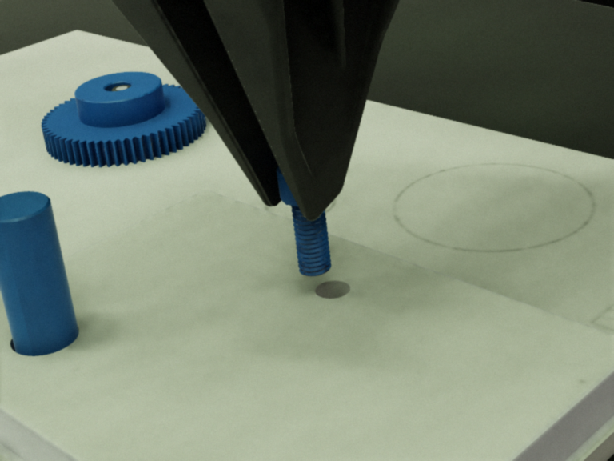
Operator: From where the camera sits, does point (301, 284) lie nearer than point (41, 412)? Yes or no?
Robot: no
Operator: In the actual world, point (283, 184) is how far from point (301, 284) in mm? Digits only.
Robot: 35
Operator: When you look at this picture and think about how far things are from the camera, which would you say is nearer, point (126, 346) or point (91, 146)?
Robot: point (126, 346)
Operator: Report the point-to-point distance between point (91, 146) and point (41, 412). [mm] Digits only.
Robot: 172
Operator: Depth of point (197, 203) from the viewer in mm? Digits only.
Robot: 337
